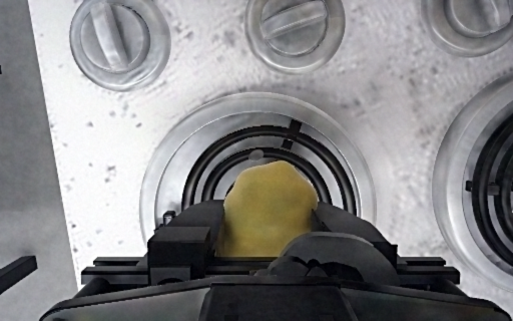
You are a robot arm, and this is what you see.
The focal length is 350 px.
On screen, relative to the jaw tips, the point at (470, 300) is lower.
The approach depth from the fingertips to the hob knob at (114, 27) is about 5 cm.
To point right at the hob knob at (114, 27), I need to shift 8 cm left and 9 cm up.
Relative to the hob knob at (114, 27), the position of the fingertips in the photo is lower.
